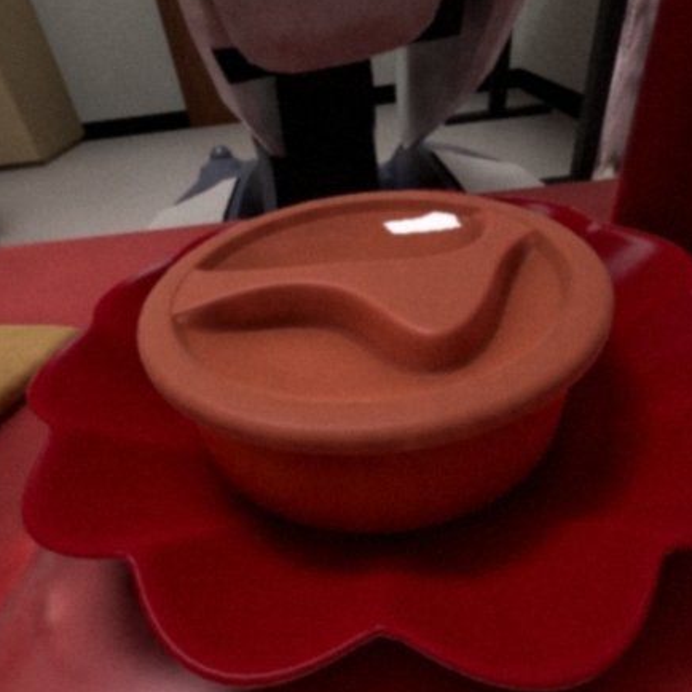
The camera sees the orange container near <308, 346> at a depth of 13.0 centimeters.
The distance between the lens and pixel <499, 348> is 11.4 centimeters.
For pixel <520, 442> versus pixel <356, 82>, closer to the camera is pixel <520, 442>.
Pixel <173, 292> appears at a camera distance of 13.6 centimeters.
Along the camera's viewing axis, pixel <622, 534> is 8.6 centimeters out.
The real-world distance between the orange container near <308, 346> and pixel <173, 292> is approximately 4.2 centimeters.
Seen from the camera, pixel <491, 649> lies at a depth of 7.2 centimeters.
